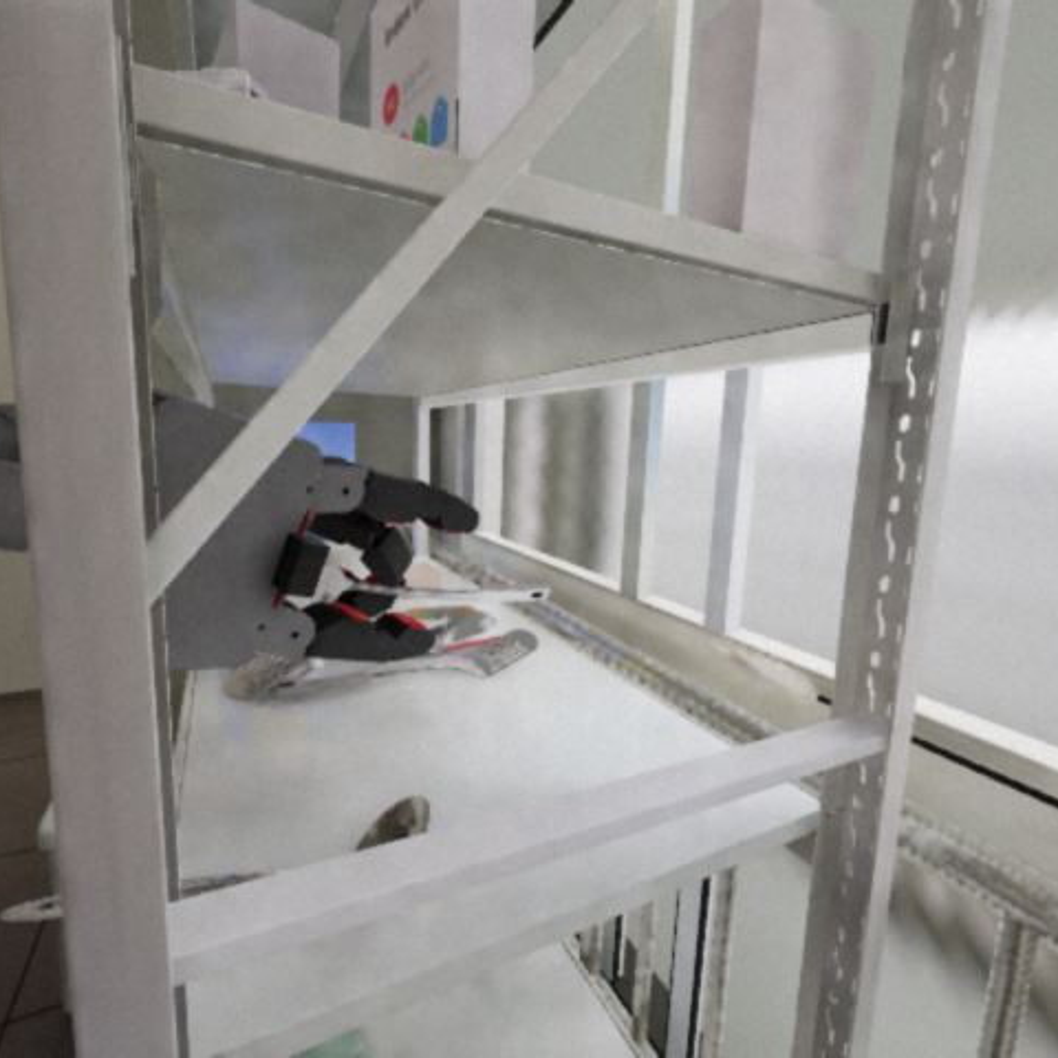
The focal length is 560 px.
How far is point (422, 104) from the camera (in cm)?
29.8
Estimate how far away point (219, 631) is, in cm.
39.6
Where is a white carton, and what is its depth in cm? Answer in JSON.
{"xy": [799, 195], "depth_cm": 35.9}
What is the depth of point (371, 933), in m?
0.33
